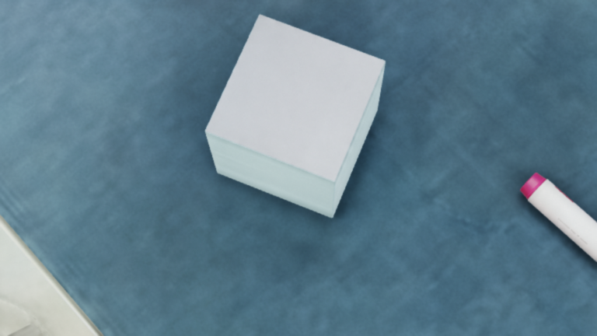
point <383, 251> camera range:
56.3 centimetres
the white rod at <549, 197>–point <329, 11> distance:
16.8 centimetres
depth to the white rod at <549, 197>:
55.4 centimetres
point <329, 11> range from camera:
60.7 centimetres
